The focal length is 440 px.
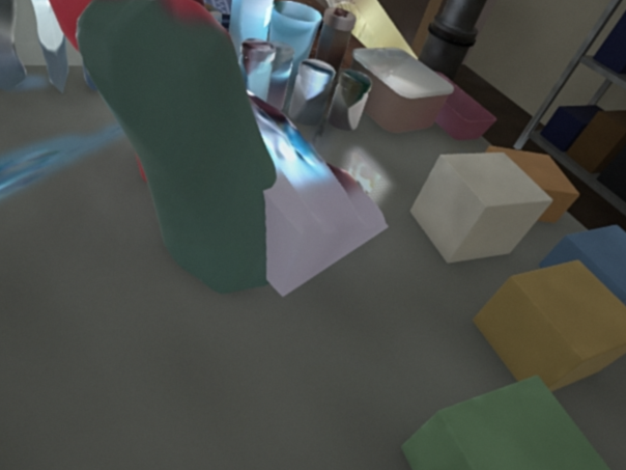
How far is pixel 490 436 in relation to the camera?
29.9 cm

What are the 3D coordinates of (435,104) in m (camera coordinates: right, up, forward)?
(0.195, 0.208, 0.706)

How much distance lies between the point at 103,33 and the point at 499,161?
43.8 cm

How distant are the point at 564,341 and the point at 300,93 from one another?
0.45 meters

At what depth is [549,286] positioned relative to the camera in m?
0.42

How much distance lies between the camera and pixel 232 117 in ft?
1.14

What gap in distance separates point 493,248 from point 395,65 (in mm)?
352

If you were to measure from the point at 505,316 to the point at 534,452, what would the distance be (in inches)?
5.82

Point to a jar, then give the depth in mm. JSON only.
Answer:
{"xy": [336, 46], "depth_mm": 733}

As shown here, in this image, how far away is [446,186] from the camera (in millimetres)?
506

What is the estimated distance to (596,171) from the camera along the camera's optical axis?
2.22 metres

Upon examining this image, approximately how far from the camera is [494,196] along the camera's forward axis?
0.47m

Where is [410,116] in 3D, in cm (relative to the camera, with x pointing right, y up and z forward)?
(15.3, 18.6, 69.4)

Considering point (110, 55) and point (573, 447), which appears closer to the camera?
point (110, 55)

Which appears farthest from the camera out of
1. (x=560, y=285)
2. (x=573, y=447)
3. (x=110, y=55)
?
(x=560, y=285)

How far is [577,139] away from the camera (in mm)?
2248

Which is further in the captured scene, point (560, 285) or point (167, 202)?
point (560, 285)

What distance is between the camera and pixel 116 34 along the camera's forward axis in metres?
0.29

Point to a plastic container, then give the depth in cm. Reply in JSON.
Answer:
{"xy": [415, 116], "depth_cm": 70.0}
